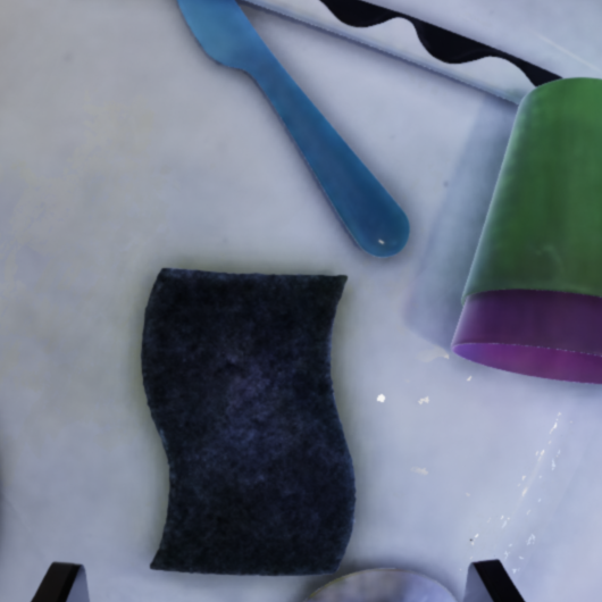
How much more depth does the blue plastic knife @ (379,209) have than the purple cup @ (588,341)?
Options: 0.042 m | 0.063 m
Answer: 0.063 m
How far is the spot at pixel (552,15) from where the picture was taken?
Options: 1.031 m | 0.506 m | 2.101 m | 0.249 m
Answer: 0.249 m
Which object, the spot at pixel (444,122) or the spot at pixel (599,133), has more distance to the camera?
Options: the spot at pixel (444,122) | the spot at pixel (599,133)
Answer: the spot at pixel (444,122)
